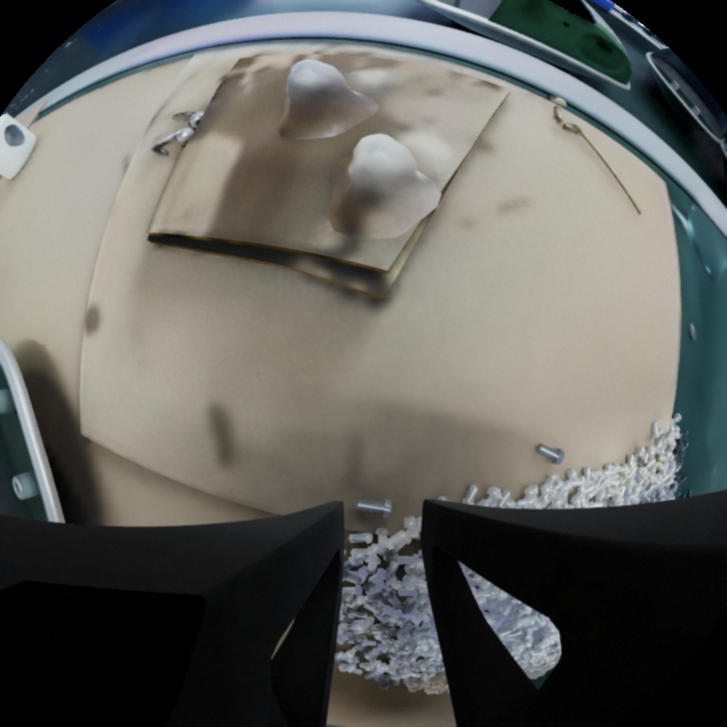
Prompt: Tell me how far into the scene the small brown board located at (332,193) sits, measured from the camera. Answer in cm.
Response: Approximately 8.2 centimetres.

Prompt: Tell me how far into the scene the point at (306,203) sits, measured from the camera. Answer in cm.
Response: Approximately 8.2 centimetres.

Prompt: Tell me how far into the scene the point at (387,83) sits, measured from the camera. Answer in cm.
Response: Approximately 8.3 centimetres.

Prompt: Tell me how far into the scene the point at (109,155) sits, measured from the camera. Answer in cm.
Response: Approximately 9.3 centimetres.

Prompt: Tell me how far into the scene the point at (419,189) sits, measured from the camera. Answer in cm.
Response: Approximately 7.9 centimetres.

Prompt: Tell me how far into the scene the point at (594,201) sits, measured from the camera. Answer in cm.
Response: Approximately 8.9 centimetres.

